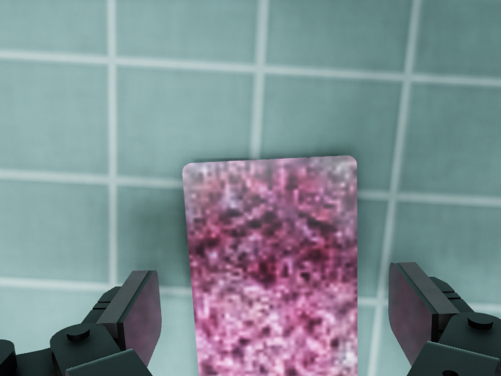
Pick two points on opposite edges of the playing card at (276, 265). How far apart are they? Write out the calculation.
Actual size ≈ 5.7 cm
Opposite edges: (189, 267), (357, 265)
Size in the image = √((357 − 189)² + (267 − 265)²) = 168 px
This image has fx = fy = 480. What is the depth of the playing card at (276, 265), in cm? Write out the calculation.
Depth = focal length × actual size ÷ size in the image = 480 × 5.7 ÷ 168 = 16.3 cm
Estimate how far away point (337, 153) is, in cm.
15.9
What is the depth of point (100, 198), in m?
0.163
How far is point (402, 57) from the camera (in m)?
0.152
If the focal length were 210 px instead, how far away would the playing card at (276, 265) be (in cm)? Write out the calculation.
Depth = focal length × actual size ÷ size in the image = 210 × 5.7 ÷ 168 = 7.1 cm
